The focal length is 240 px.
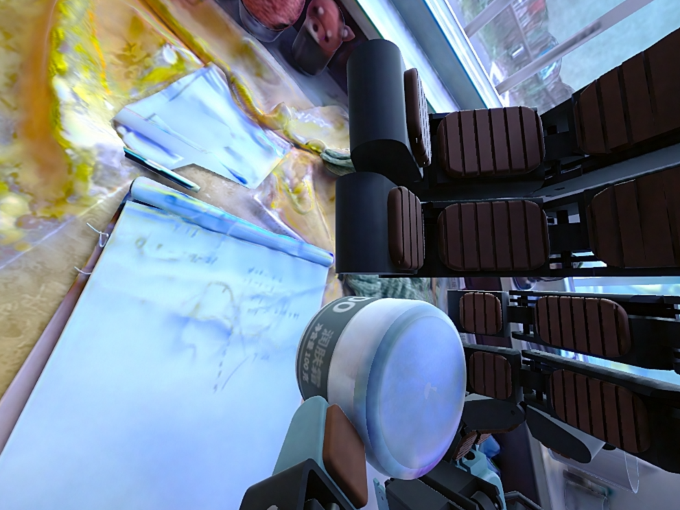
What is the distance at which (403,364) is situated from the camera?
3.35 inches

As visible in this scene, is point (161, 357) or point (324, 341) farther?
point (161, 357)

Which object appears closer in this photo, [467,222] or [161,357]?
[467,222]

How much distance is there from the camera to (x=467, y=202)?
64mm

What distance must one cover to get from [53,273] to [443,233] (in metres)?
0.278

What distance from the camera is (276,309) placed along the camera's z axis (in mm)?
275

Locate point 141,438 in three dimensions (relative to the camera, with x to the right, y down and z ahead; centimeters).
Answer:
(-15.8, 14.6, 19.7)

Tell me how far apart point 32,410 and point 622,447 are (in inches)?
12.23

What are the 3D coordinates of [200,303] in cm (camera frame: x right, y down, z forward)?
(-13.4, 4.6, 23.4)

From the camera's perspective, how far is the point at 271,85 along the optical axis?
305mm

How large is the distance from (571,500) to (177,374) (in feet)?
2.138

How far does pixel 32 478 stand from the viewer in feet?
0.540

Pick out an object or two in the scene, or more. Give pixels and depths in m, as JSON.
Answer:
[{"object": "small grey cup", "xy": [257, 27], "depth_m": 0.299}, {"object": "dark pot", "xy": [313, 63], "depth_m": 0.340}, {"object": "small white sheet", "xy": [245, 158], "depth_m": 0.280}, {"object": "short white cylindrical container", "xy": [332, 318], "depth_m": 0.110}, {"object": "pen", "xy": [172, 177], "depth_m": 0.230}]

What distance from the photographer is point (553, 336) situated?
88 mm

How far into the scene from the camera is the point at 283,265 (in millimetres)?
284

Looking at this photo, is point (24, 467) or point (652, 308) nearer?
point (652, 308)

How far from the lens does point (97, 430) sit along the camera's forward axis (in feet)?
0.604

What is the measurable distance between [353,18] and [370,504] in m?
0.636
